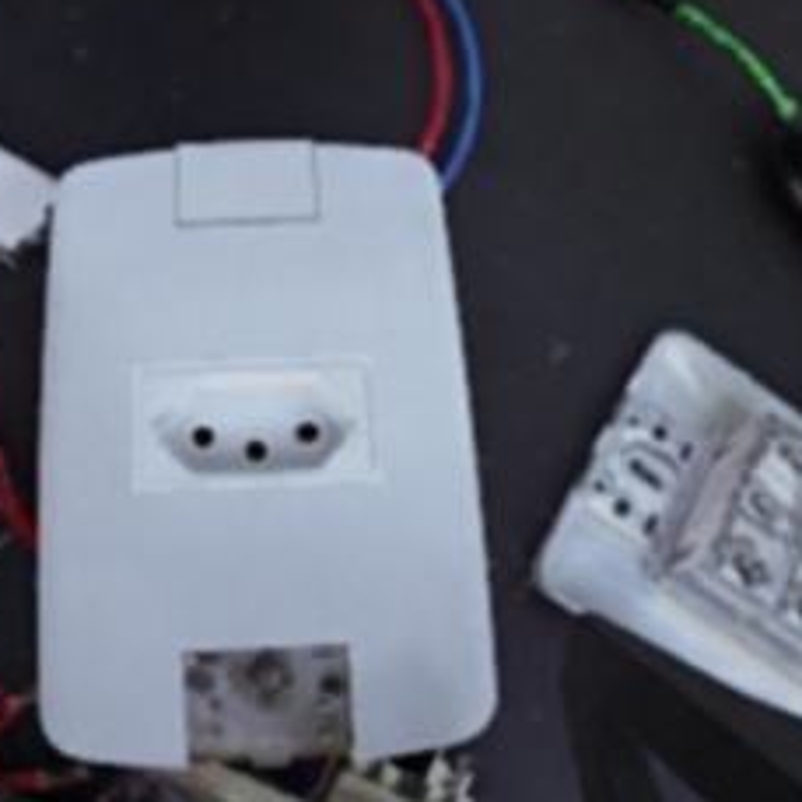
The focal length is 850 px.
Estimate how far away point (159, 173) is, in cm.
16.1
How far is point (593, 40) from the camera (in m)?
0.242
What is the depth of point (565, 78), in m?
0.236
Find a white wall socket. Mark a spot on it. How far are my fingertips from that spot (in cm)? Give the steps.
Where the fingertips would meet: pixel (252, 676), depth ~ 11.3 cm
White wall socket: pixel (232, 562), depth ~ 13.9 cm
Forward = object depth - fingertip depth = 13.9 - 11.3 = 2.6 cm
Right of the fingertips ~ -0.4 cm
Down from the fingertips ~ -1.1 cm
Distance = sqrt(forward**2 + right**2 + down**2) = sqrt(2.6**2 + (-0.4)**2 + (-1.1)**2) = 2.9 cm
